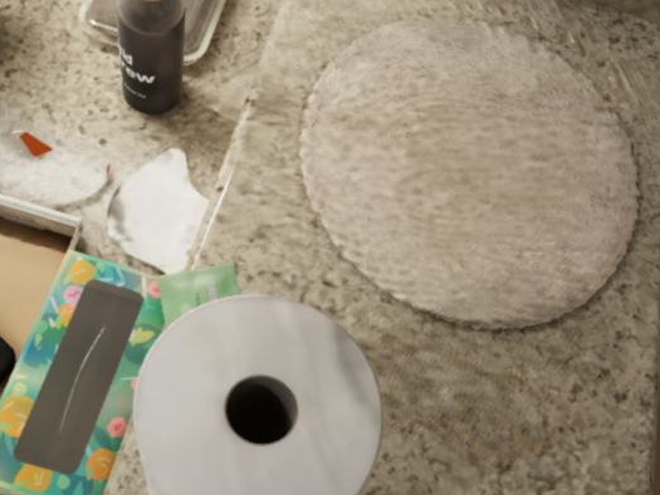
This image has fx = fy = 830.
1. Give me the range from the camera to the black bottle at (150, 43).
869 mm
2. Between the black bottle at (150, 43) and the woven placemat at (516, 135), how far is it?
416 mm
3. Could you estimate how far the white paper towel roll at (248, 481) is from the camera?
475 mm
